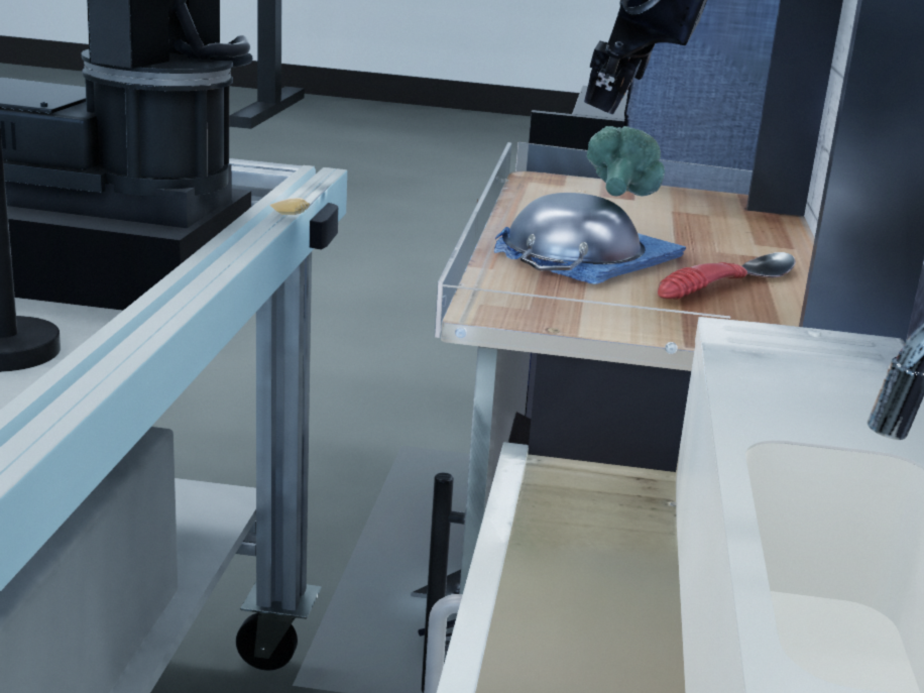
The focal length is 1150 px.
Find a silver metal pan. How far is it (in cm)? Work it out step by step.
Location: (596, 222)
Edge pixels: (503, 239), (632, 222)
Size in pixels = sqrt((632 - 503)^2 + (239 - 222)^2) = 130 px
Actual size: about 8.8 cm
Distance from the camera = focal length * actual size / size in pixels = 1150 * 8.8 / 130 = 77.8 cm
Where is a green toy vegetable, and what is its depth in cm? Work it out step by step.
Location: (637, 166)
Edge pixels: (589, 161), (658, 161)
Size in pixels = 658 - 589 = 69 px
Actual size: about 4.8 cm
Distance from the camera = focal length * actual size / size in pixels = 1150 * 4.8 / 69 = 80.0 cm
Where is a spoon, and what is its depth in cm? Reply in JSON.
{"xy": [778, 262], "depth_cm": 80.0}
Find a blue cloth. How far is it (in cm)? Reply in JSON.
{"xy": [668, 251], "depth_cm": 79.0}
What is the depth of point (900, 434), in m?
0.393
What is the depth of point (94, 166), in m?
0.764
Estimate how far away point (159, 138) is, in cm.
74.3
